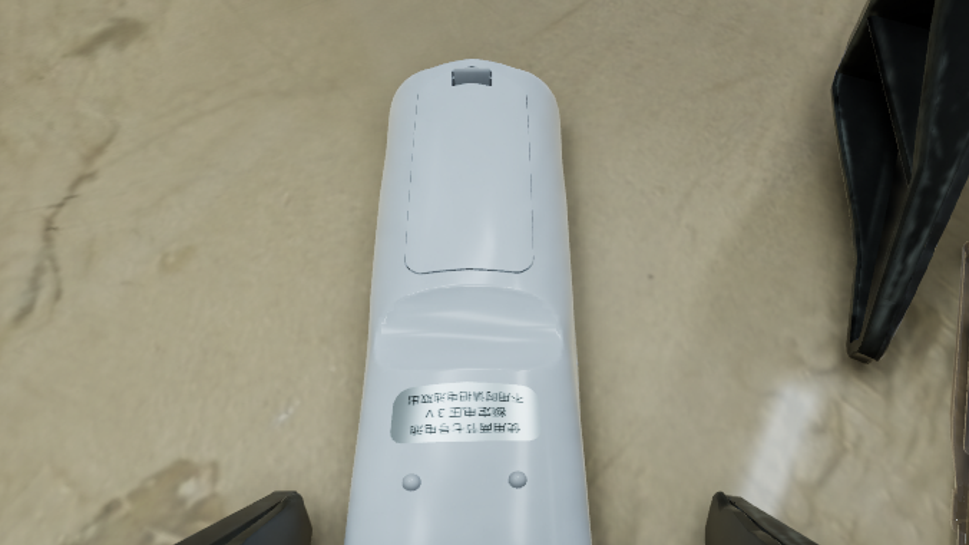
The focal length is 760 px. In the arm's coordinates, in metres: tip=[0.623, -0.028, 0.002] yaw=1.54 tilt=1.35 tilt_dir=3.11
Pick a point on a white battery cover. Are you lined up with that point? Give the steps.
White battery cover: at (472, 169)
Going straight down, the gripper lands at: (505, 514)
Offset right in the image: about -0.008 m
Offset up in the image: about 0.075 m
Image right, in the arm's axes = (cos(yaw), sin(yaw)) = (cos(1.54), sin(1.54)) = (0.031, 1.000)
Image up, in the arm's axes = (-sin(yaw), cos(yaw)) = (-1.000, 0.031)
Move = offset right * image right + offset up * image up = -0.008 * (0.031, 1.000) + 0.075 * (-1.000, 0.031) = (-0.075, -0.006) m
Target = tip + move = (0.623, -0.028) + (-0.075, -0.006) = (0.548, -0.034) m
Length of the move = sqrt((-0.075)^2 + (-0.006)^2) = 0.075 m
Lined up (within 0.02 m)? 0.075 >= 0.02, so no
